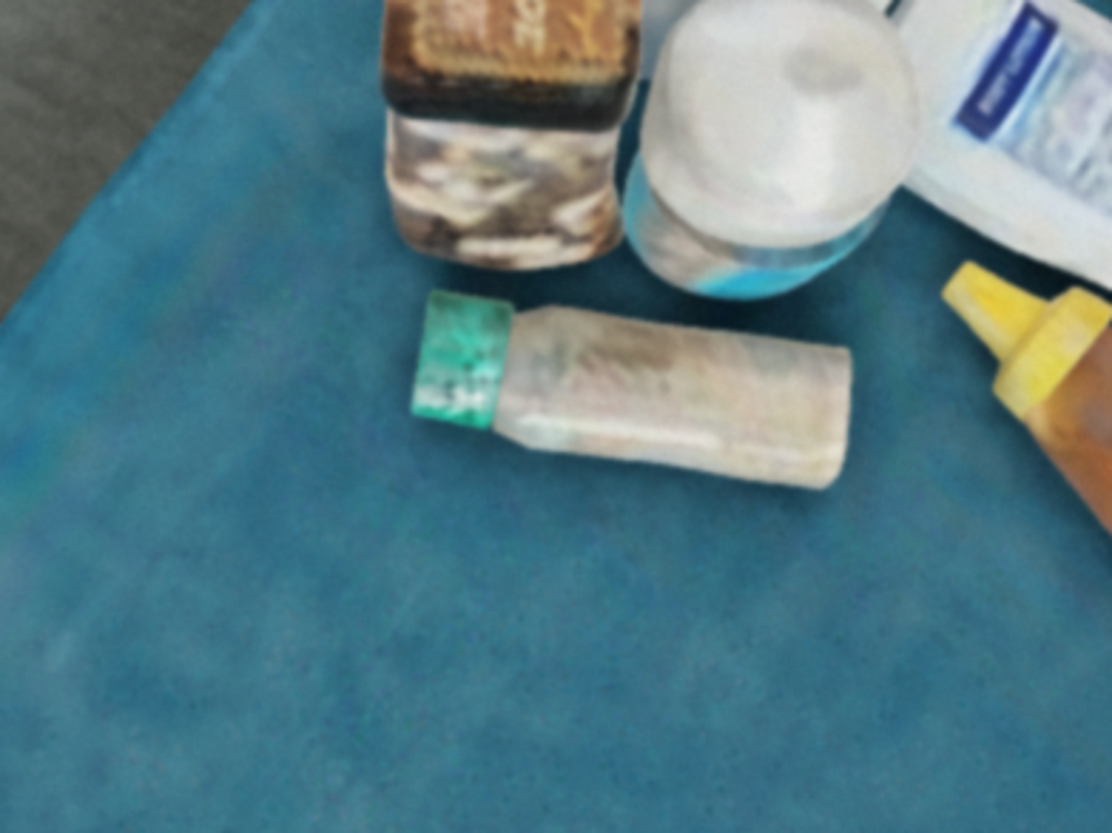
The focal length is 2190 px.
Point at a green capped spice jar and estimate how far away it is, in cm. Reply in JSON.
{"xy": [766, 396], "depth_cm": 56.6}
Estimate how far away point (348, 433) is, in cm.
59.2
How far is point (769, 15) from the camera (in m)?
0.56
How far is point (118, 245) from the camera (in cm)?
60.9
